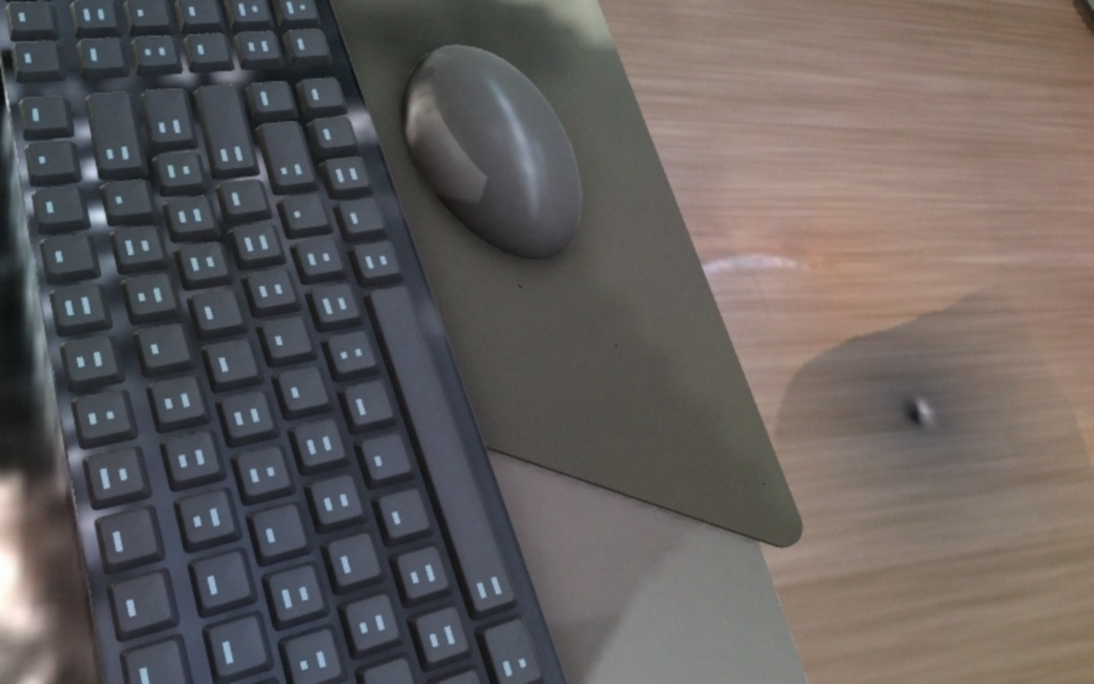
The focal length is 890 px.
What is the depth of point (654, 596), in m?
0.306
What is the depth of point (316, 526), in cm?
27.2
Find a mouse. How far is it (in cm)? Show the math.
Position in the image: (465, 104)
Edges: (426, 54), (562, 250)
Apparent span = √((562 - 426)² + (250 - 54)²) = 239 px
Physical span ≈ 9.6 cm
Depth = focal length · physical span / apparent span = 890 · 9.6 / 239 = 35.7 cm
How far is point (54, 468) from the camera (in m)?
0.270
